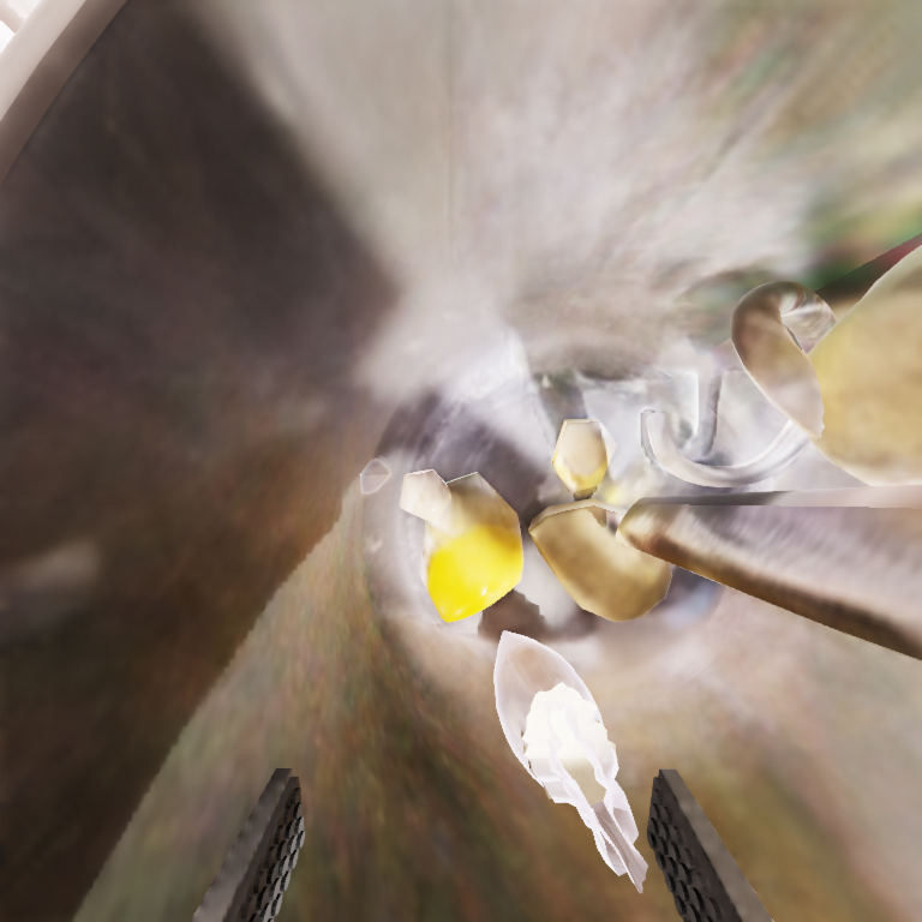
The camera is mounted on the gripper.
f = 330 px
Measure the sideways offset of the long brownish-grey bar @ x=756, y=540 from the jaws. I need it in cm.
With respect to the gripper tips, the lateral displacement of the long brownish-grey bar @ x=756, y=540 is 13.6 cm right.
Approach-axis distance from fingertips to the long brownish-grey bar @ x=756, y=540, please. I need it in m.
The gripper's remaining advance to be level with the long brownish-grey bar @ x=756, y=540 is 0.059 m.
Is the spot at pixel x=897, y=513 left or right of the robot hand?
Horizontally, the spot at pixel x=897, y=513 is offset from the gripper to the right.
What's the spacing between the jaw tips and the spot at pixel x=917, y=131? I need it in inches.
The distance from the fingertips to the spot at pixel x=917, y=131 is 13.2 in.
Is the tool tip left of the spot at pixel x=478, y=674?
Yes.
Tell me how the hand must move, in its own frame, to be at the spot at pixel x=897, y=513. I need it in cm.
In the end effector's own frame, reaching the spot at pixel x=897, y=513 takes a move of 14.7 cm right, 7.0 cm up and 2.1 cm forward.
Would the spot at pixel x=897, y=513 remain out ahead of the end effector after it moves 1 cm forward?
Yes.
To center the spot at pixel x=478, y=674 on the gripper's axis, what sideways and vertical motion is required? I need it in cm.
The sideways and vertical offset from the gripper's axis to the spot at pixel x=478, y=674 is 1.4 cm right and 16.6 cm down.
